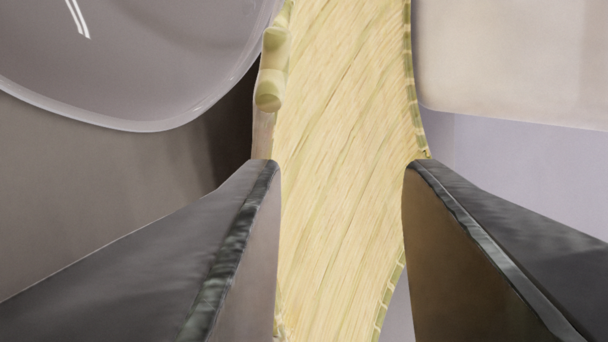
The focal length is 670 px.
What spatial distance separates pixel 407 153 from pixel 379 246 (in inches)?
2.57

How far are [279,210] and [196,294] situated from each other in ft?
0.198

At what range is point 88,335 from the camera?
0.055 metres

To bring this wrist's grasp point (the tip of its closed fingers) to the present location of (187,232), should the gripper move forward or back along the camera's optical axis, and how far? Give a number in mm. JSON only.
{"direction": "back", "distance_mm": 48}

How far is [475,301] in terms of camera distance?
0.078 meters

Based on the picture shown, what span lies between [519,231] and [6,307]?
0.188 ft

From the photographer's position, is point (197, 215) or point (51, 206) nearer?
point (197, 215)

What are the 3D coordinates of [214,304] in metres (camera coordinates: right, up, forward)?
(-0.008, -0.012, 0.061)

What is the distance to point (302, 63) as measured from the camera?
0.247 metres

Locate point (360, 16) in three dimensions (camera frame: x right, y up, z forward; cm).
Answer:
(2.6, 7.2, 31.1)

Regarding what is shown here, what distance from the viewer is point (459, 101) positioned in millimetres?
398

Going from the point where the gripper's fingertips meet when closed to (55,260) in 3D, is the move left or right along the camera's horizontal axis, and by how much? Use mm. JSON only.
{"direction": "left", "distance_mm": 60}

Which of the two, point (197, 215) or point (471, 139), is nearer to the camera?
point (197, 215)

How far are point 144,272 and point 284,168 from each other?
0.559 feet

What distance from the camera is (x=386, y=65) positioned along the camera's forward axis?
1.175 ft

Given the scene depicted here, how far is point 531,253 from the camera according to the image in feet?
0.244

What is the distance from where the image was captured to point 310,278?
0.273 m

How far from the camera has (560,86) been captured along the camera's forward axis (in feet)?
1.201

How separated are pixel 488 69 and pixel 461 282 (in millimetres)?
314

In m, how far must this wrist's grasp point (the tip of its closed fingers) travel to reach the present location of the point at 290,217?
0.119

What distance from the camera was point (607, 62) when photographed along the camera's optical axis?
0.350m

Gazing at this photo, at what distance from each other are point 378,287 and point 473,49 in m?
0.143

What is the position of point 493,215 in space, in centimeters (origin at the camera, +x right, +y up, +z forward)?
(2.5, -0.6, 8.8)

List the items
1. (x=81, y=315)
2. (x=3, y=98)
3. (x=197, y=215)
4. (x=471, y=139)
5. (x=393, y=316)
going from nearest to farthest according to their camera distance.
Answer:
(x=81, y=315) → (x=197, y=215) → (x=3, y=98) → (x=393, y=316) → (x=471, y=139)

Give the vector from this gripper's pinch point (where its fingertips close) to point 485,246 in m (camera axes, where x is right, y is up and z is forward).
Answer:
(0.014, 0.004, -0.053)

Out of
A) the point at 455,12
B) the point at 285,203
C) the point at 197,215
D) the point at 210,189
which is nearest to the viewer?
the point at 197,215

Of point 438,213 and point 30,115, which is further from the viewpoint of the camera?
point 30,115
